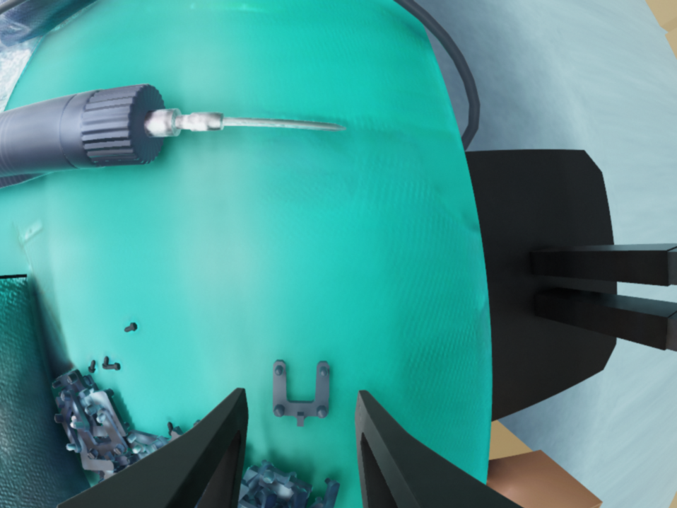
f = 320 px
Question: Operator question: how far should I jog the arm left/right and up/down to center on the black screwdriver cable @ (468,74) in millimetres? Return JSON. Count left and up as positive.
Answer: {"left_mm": -76, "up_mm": 123}

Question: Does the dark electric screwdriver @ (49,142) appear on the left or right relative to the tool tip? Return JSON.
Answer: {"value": "left"}

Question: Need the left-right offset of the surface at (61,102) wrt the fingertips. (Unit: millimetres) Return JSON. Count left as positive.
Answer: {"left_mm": 95}

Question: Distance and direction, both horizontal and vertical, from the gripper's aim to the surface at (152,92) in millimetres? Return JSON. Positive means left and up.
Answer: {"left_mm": 56, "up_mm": 109}

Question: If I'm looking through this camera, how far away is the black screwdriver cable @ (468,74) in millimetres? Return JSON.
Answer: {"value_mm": 117}

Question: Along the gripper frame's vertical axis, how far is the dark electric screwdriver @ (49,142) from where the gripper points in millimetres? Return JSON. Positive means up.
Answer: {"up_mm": 96}

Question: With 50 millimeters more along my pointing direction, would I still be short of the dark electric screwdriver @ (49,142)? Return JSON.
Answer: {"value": false}

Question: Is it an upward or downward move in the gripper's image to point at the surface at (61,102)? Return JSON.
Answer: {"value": "up"}

